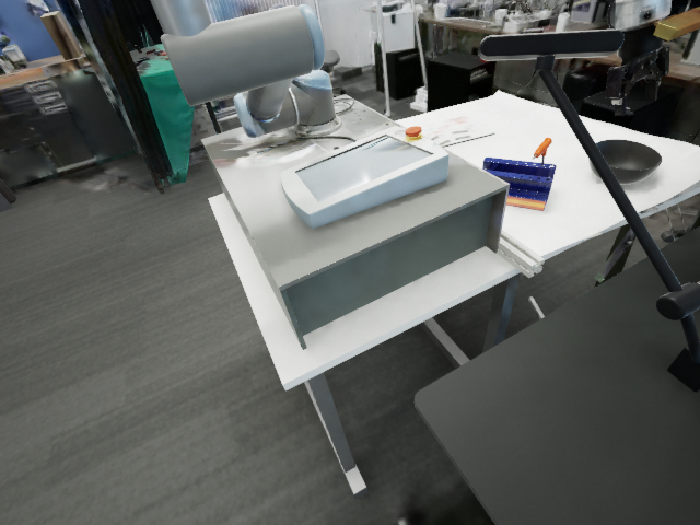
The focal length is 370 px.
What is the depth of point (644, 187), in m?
1.01
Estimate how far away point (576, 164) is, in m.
1.14
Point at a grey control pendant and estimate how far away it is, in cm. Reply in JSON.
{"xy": [363, 182], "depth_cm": 77.4}
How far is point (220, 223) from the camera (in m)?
1.17
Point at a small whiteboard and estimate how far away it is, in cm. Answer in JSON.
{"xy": [457, 123], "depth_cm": 144.2}
